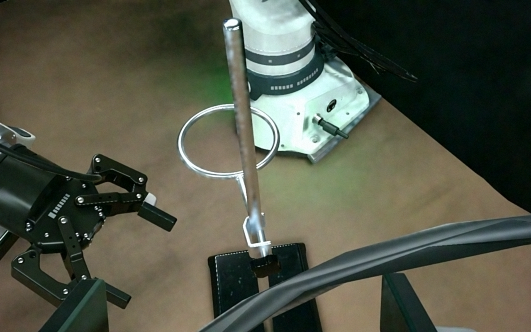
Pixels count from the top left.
Prompt: Tell me which way, left or right, the TCP should go for the surface at 102,174.
1. left
2. right
Response: 1

Prompt: If the hand keeps moving straight where it points, how far until the fingertips are level with the surface at 254,197?
1. 149 mm
2. 302 mm
3. 73 mm
Response: 1

Prompt: At what distance from the camera does the surface at 243,64 appear?
1. 239 mm
2. 506 mm
Response: 1

Prompt: how far away is the surface at 102,174 from the camera in this shot
1. 515 mm
2. 350 mm
Response: 1

Prompt: My fingers vs the surface at 243,64: how far apart, left to right in millimeters?
Response: Left 3 mm

